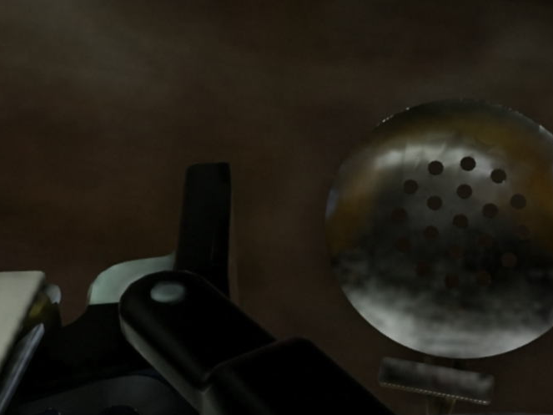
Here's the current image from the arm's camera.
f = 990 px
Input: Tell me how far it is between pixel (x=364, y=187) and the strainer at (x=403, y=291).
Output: 20 mm
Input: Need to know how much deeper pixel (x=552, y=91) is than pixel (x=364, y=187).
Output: 60 mm
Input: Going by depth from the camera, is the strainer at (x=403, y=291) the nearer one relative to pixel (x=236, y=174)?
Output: Yes
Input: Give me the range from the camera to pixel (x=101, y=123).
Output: 224 mm
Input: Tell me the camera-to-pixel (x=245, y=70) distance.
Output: 226 mm
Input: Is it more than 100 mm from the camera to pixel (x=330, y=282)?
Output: Yes
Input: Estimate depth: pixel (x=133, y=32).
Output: 226 mm
